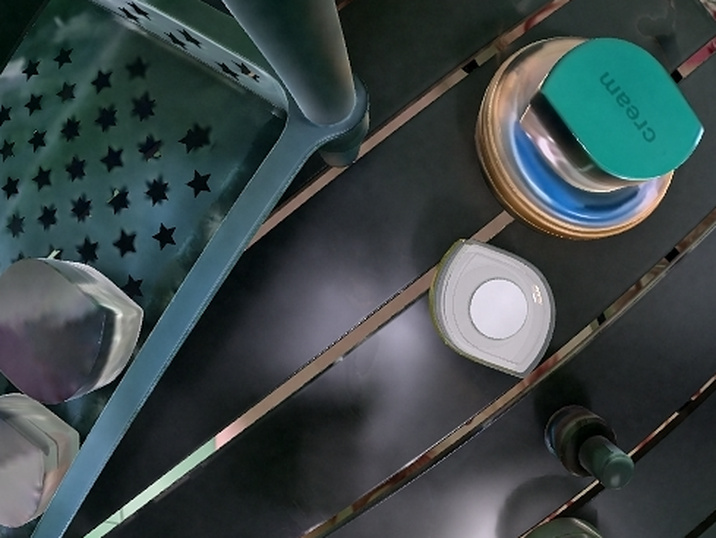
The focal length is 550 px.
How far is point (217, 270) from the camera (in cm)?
16.8
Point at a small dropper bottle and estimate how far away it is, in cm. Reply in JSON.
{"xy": [565, 444], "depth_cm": 20.3}
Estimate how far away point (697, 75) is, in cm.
21.0
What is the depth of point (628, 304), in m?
0.226
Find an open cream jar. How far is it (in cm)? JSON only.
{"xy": [488, 312], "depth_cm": 19.8}
